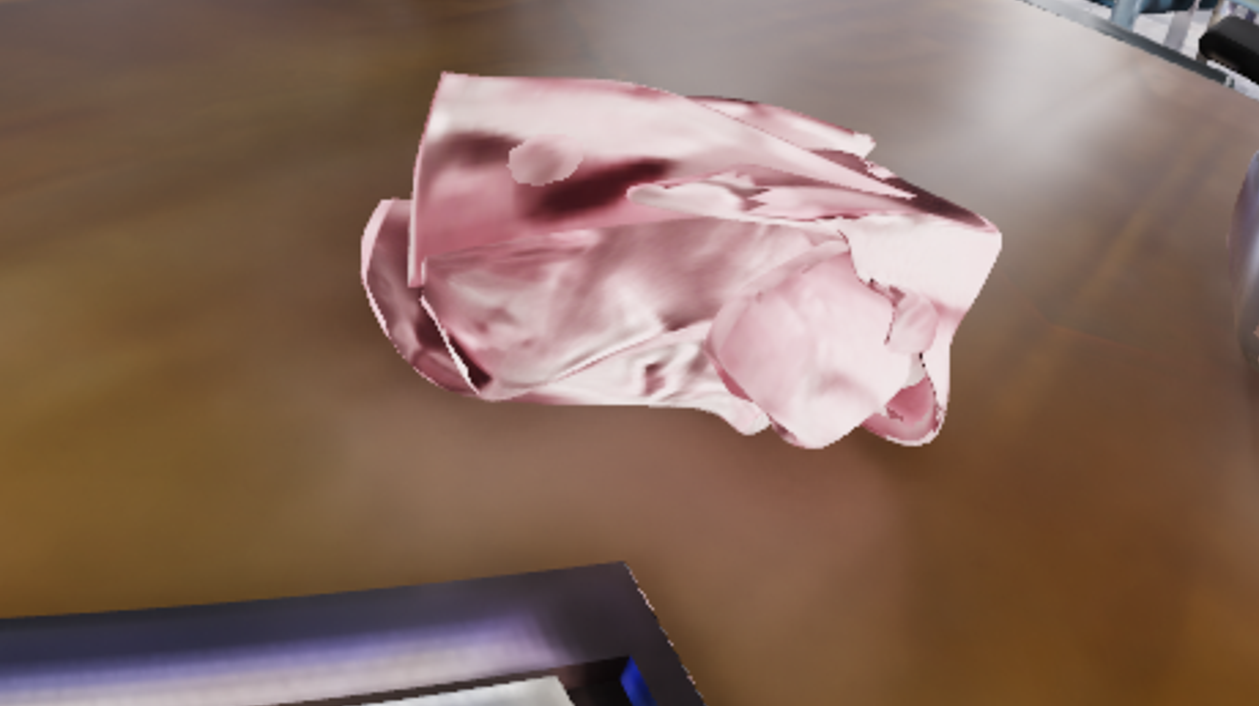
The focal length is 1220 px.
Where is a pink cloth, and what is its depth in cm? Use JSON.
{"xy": [827, 316], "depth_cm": 20.2}
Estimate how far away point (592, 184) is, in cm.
21.6
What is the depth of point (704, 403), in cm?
22.1
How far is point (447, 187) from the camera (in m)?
0.197
